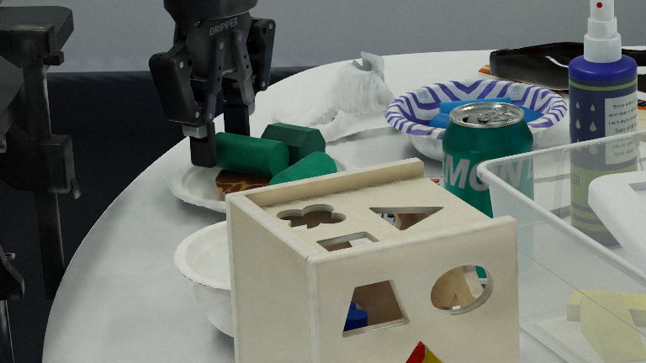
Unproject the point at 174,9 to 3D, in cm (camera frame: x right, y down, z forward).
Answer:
(-11.6, -13.5, 201.3)

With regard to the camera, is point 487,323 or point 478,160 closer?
point 487,323

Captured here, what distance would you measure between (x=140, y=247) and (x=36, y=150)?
0.409 ft

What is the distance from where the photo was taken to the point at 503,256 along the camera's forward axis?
1.586 meters

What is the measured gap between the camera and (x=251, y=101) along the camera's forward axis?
208.0 cm

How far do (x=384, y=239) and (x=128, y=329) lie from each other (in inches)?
11.50

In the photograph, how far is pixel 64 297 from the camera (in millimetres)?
1876

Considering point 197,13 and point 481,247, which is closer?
point 481,247

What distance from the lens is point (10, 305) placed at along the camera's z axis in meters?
3.876

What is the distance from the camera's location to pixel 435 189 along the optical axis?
65.84 inches

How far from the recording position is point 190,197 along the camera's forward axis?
6.609 feet

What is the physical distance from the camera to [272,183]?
2.019 meters

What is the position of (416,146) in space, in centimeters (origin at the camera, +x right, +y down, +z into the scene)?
(7.7, -2.9, 212.4)

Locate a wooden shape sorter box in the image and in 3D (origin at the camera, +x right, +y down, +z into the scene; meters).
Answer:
[389,274], at (0.040, 0.056, 1.556)

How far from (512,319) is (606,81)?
325 millimetres

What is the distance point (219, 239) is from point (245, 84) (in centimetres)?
27.3

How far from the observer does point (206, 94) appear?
6.659 feet

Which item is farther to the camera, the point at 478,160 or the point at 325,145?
the point at 325,145
